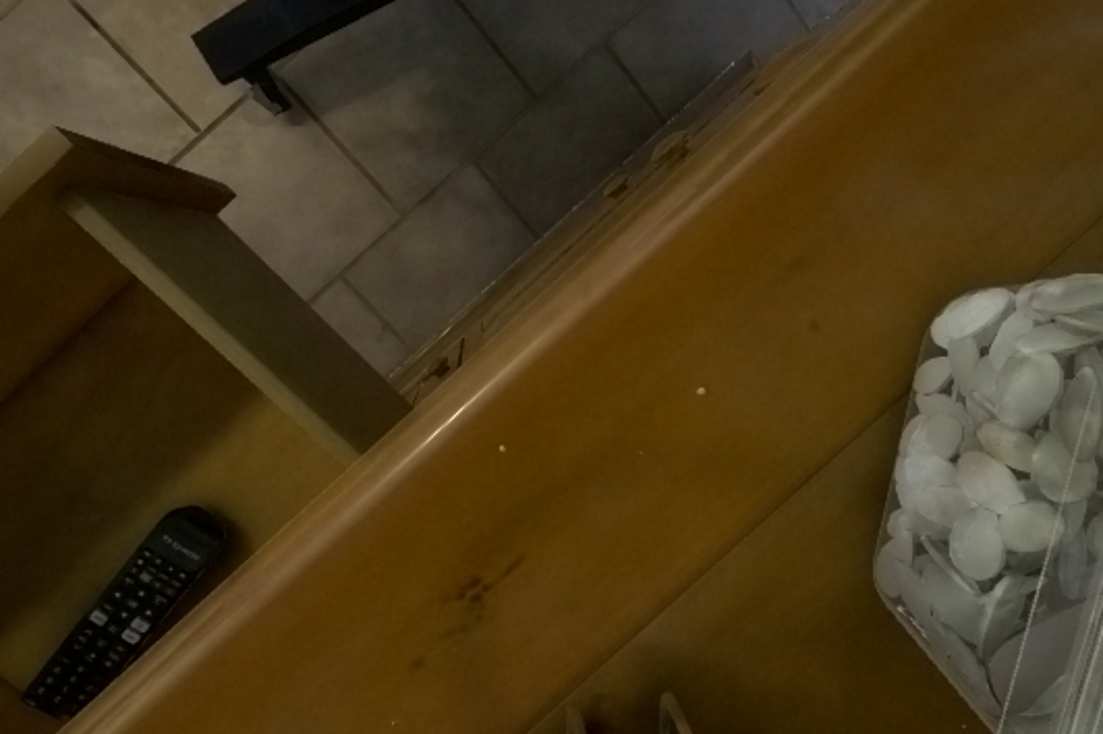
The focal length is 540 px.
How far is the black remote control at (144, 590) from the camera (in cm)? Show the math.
True size ≈ 17.4 cm
Edge pixels: (45, 712), (208, 512)
Size in the image = √((208 - 45)² + (712 - 512)²) = 258 px
Distance = focal length × true size / size in the image = 540 × 17.4 / 258 = 36.4 cm
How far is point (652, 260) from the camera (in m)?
0.140
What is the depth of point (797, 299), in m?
0.148
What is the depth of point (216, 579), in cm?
39.0
